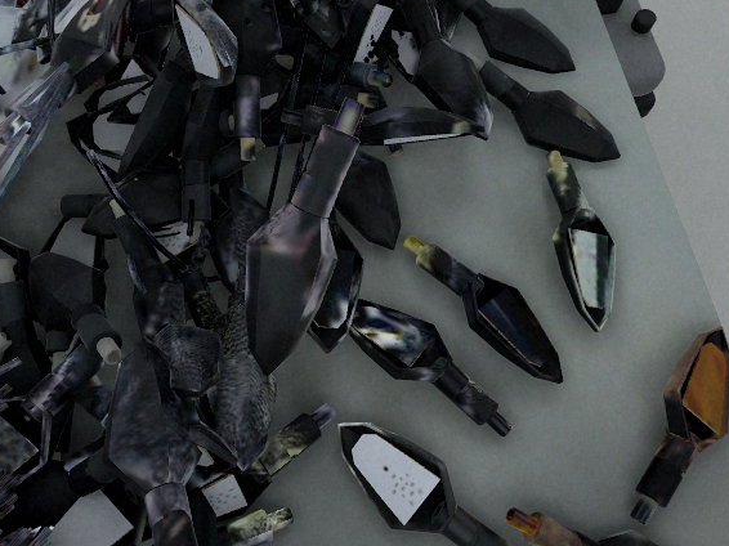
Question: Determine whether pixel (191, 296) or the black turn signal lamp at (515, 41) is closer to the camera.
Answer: Pixel (191, 296)

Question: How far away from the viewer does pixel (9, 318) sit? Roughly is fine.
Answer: Roughly 14 inches

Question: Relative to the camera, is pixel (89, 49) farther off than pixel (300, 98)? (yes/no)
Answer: No

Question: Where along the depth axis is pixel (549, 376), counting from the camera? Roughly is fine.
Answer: Roughly 14 inches

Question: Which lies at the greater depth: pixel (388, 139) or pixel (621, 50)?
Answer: Pixel (621, 50)

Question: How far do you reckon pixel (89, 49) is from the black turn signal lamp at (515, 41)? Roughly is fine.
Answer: Roughly 12 inches

